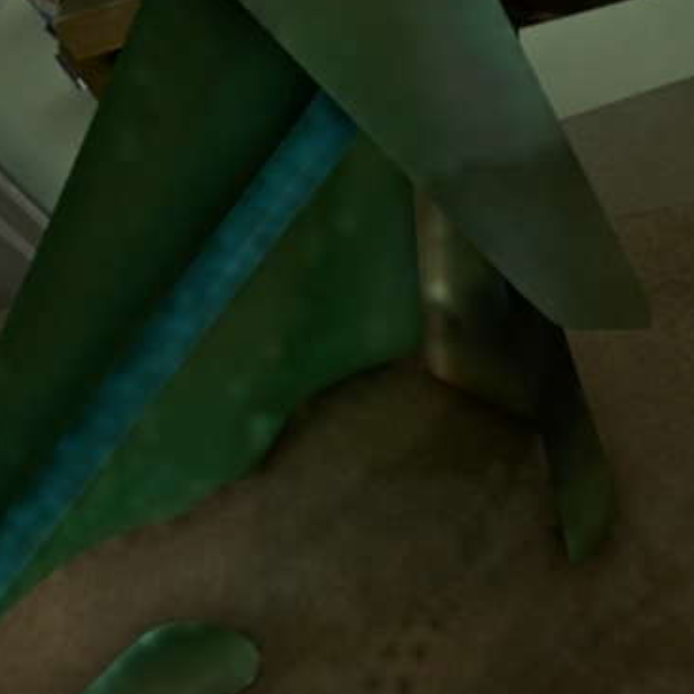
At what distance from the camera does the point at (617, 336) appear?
17.2 cm.
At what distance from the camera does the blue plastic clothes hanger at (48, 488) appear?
7.5 cm.
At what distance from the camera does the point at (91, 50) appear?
43.1 cm.
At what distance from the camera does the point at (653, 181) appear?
119.9 cm.
